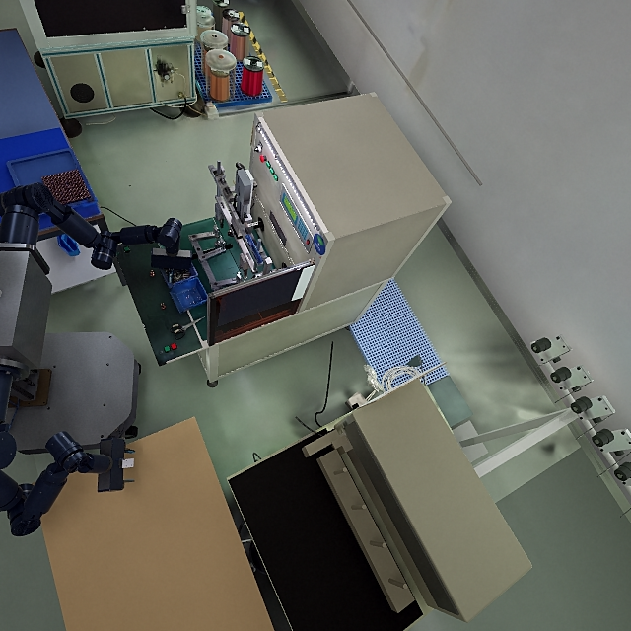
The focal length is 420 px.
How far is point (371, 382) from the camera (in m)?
2.081
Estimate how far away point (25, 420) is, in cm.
185.4
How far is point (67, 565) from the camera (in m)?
1.448
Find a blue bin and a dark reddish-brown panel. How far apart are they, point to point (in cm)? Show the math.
Blue bin: pixel (192, 284), depth ≈ 191.6 cm
Dark reddish-brown panel: pixel (254, 319), depth ≈ 182.0 cm
Difference across the image ≈ 33.5 cm
Depth difference = 191.6 - 182.0 = 9.6 cm
Distance = √(difference across the image² + depth difference²) = √(33.5² + 9.6²) = 34.8 cm
